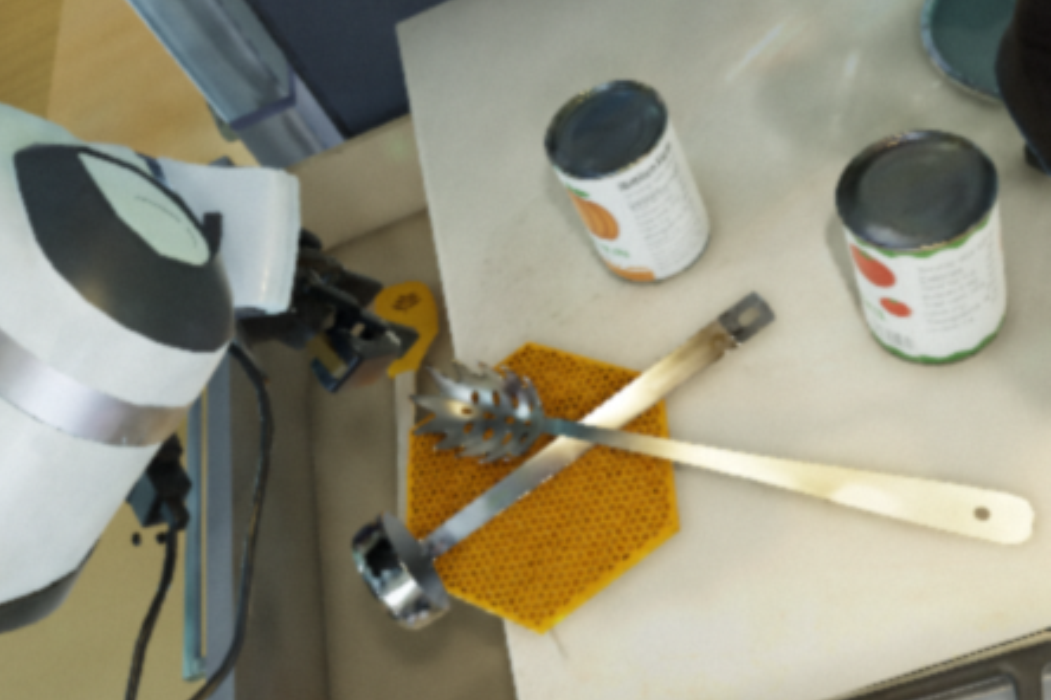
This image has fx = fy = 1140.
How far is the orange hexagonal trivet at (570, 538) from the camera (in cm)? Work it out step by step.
Real size ≈ 13.8 cm
Edges: (476, 605), (672, 467)
Apparent size = √((672 - 476)² + (605 - 467)²) = 240 px
Distance from the camera = focal length × real size / apparent size = 1140 × 13.8 / 240 = 65.5 cm
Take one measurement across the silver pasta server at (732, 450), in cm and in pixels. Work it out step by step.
Real size ≈ 34.6 cm
Edges: (409, 399), (1015, 495)
Apparent size = √((1015 - 409)² + (495 - 399)²) = 614 px
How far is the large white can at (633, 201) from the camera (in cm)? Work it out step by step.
Real size ≈ 13.3 cm
Edges: (590, 87), (664, 281)
Apparent size = √((664 - 590)² + (281 - 87)²) = 208 px
Distance from the camera = focal length × real size / apparent size = 1140 × 13.3 / 208 = 72.9 cm
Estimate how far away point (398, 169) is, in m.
1.101
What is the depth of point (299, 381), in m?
1.058
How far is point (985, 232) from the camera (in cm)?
55.6
